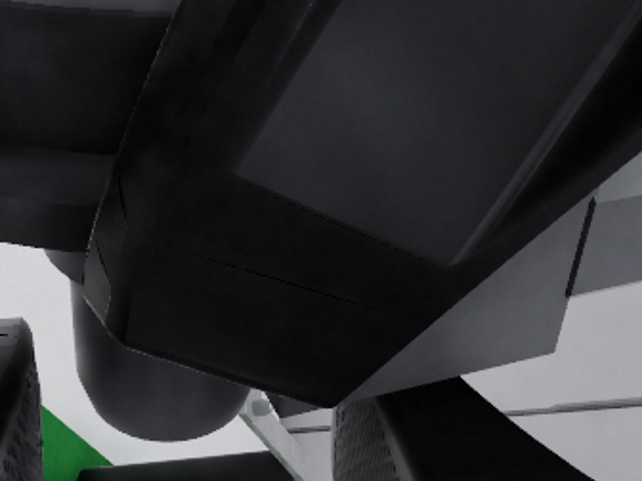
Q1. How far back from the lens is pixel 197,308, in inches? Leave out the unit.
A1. 2.4

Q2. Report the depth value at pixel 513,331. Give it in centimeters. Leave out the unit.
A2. 9.7

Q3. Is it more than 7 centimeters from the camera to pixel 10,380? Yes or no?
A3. Yes.

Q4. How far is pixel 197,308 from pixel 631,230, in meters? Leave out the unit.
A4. 0.050

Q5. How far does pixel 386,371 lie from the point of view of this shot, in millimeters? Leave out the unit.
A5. 93

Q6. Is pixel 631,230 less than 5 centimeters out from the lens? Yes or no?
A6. No.

